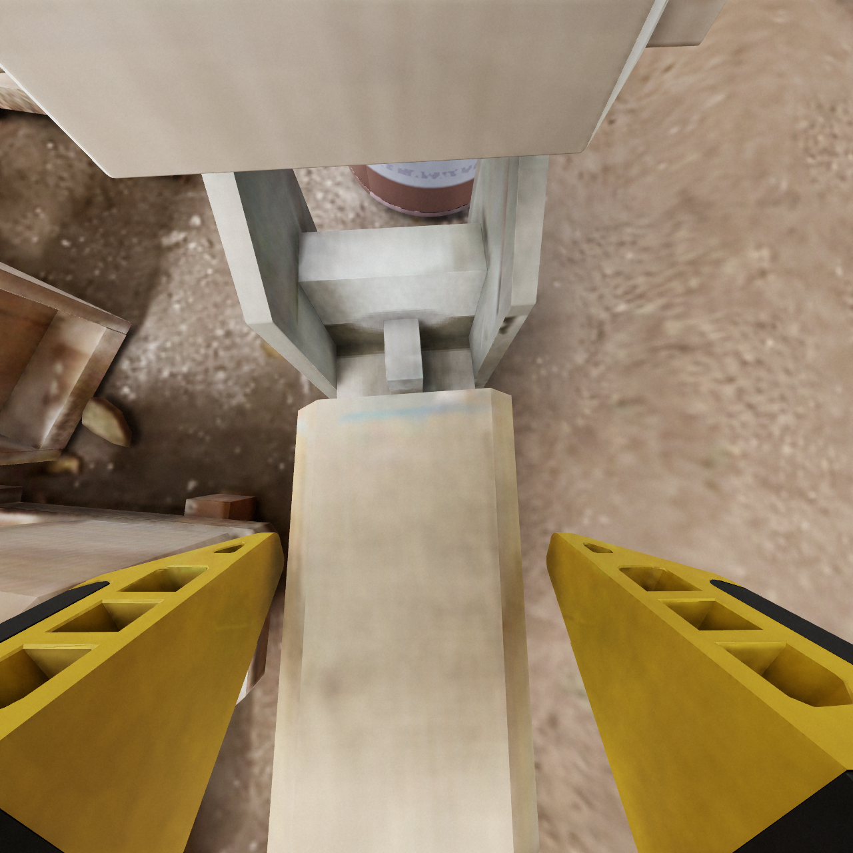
If the end effector wanted to touch the small tan flake at (106, 418), how should it shift along each of its own axes in inches? Roughly is fine. Write numbers in words. -> Seven inches left, zero inches up, four inches forward.
Find the distance between the spot at (260, 642) and the camera. In inches, please. Roughly is fine. Write numbers in words. -> Six inches.
vertical gripper-frame offset to the spot at (260, 642) in inches? Roughly is fine. Write numbers in words. -> Three inches down.
Exercise: find the lateral displacement from the fingertips to the spot at (56, 448). In inches, please. Roughly is fine. Write numbers in words. -> Nine inches left.
